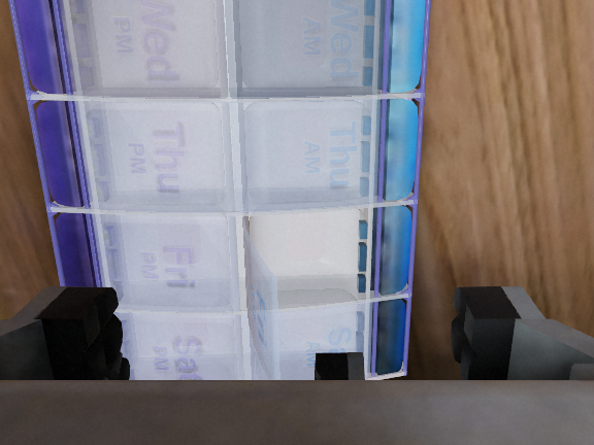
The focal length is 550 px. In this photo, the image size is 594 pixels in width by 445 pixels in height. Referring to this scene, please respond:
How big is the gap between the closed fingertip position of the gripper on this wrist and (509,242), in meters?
0.101

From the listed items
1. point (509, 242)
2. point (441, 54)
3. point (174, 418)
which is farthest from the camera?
point (509, 242)

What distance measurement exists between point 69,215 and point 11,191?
0.030 m

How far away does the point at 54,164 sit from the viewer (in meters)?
0.160

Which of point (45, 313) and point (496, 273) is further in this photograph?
point (496, 273)

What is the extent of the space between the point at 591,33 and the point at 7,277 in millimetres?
208

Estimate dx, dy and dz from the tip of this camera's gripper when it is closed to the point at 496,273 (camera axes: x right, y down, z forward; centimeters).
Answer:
(7.6, -0.2, 6.6)

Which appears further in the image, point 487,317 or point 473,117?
point 473,117

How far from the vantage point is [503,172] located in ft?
0.602

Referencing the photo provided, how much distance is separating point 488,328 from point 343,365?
6.2 centimetres

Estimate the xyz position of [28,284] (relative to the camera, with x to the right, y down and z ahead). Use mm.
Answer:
(-91, 21, 192)

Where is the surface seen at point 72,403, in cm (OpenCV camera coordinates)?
(-2.9, 2.4, 7.3)

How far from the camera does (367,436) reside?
0.065 metres

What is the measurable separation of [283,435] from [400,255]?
0.374 feet

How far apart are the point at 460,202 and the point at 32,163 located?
0.141 m

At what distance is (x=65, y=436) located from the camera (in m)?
0.068

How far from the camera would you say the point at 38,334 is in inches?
4.44

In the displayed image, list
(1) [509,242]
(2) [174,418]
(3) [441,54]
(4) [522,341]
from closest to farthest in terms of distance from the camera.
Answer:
(2) [174,418], (4) [522,341], (3) [441,54], (1) [509,242]

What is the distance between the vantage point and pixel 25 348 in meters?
0.111

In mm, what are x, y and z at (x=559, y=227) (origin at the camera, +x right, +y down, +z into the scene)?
(94, 2, 191)

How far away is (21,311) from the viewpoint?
0.116 meters

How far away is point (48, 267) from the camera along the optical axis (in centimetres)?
19.0

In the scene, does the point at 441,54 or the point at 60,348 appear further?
the point at 441,54

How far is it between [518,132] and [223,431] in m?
0.150

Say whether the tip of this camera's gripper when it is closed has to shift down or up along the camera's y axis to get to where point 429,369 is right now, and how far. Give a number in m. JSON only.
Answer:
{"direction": "down", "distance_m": 0.036}

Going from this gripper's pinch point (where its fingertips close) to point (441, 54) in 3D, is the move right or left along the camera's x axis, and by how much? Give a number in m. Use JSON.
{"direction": "right", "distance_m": 0.048}

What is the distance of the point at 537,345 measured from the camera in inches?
4.04
